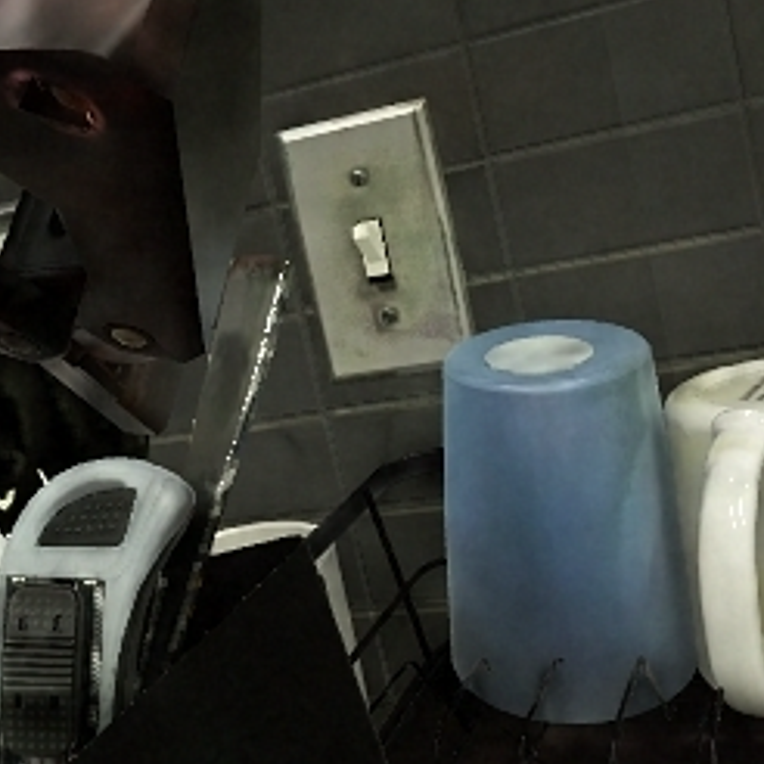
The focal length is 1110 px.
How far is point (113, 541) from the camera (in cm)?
23.8
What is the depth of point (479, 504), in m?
0.376
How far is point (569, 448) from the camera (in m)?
0.358
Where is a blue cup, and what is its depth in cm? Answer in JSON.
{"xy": [597, 479], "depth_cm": 36.0}
